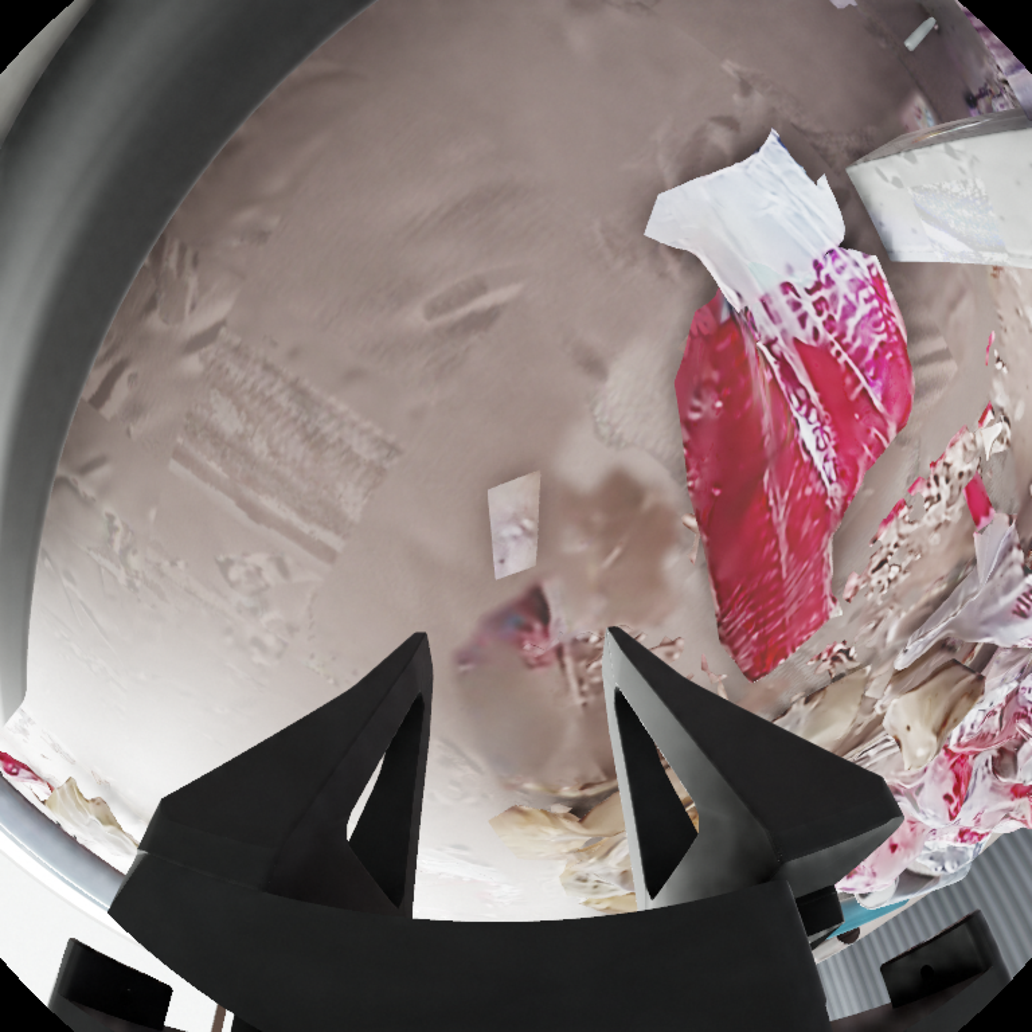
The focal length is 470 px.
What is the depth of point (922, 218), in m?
0.105
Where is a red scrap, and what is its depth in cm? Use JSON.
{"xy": [792, 415], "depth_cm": 15.4}
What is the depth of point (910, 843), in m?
0.301
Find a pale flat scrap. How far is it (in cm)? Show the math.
Location: (523, 518)
Opposite edges: (490, 524), (538, 524)
Apparent span = 538 - 490 = 48 px
Real span ≈ 1.8 cm
Distance = focal length · real span / apparent span = 470 · 1.8 / 48 = 17.6 cm
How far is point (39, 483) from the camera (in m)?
0.111
